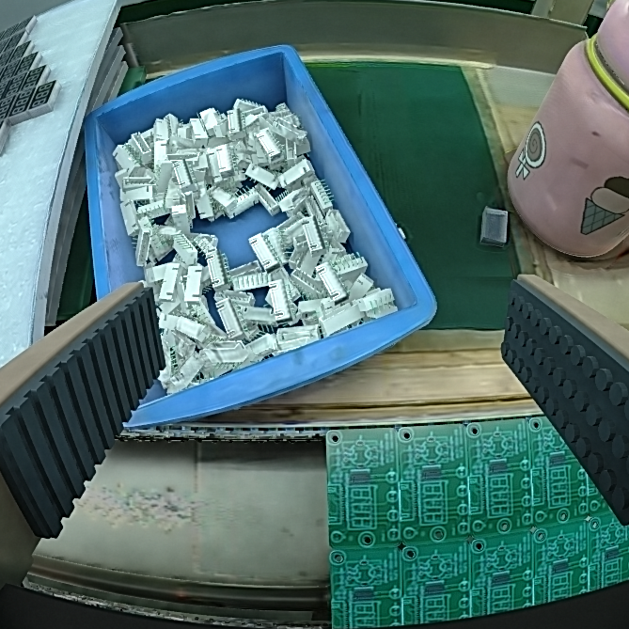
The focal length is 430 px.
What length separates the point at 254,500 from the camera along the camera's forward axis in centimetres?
30.7

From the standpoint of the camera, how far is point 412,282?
0.548ft

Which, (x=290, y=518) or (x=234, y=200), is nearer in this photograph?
(x=234, y=200)

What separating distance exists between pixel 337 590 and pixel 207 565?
0.149 metres

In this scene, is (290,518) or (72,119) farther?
(290,518)

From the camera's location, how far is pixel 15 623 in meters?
0.018

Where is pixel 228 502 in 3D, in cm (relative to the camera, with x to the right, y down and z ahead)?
(-6.8, 14.3, 30.7)

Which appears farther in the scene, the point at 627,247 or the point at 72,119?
the point at 627,247

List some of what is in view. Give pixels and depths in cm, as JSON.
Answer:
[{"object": "white connector", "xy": [167, 237], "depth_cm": 23.1}, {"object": "pink water bottle", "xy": [555, 168], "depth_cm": 19.0}]

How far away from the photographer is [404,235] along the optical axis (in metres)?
0.246

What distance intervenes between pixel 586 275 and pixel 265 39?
28.8 centimetres

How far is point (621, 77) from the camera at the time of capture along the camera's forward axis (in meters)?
0.131

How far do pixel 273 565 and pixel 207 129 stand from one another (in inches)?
11.92

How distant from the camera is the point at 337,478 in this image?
208mm

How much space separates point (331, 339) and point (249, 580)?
9.29 inches

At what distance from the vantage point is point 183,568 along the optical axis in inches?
11.39

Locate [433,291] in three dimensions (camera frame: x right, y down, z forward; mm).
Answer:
(66, -13, 233)

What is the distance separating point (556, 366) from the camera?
6.7cm
